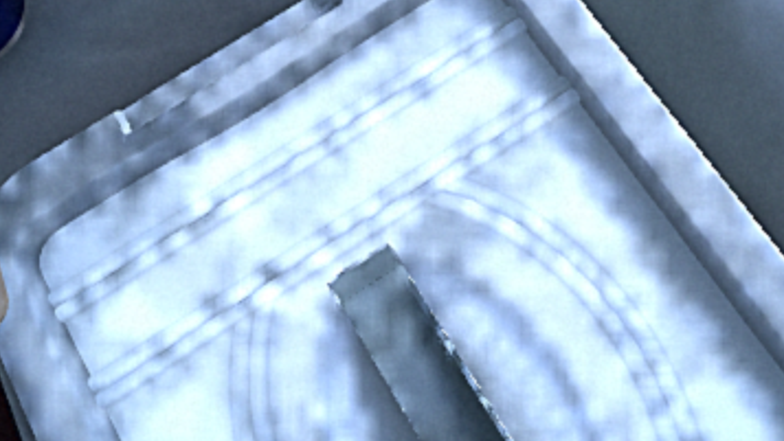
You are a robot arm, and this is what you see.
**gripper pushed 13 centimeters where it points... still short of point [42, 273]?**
yes

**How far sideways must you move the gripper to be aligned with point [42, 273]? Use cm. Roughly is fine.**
From here, 14 centimeters left.

